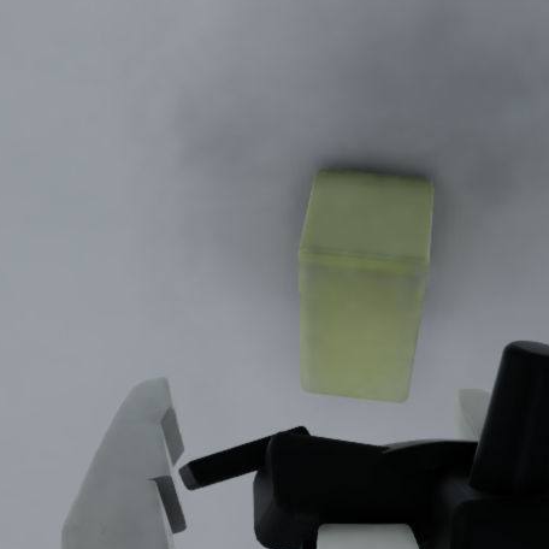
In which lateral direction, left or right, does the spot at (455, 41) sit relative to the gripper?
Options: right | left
right
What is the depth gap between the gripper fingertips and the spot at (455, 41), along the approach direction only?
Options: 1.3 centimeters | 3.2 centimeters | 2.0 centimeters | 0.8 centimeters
3.2 centimeters
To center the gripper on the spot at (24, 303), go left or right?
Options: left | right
left
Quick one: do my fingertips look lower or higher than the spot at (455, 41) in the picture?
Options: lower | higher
lower
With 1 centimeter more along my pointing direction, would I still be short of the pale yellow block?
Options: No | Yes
Yes
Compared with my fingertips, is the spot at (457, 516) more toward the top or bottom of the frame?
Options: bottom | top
bottom
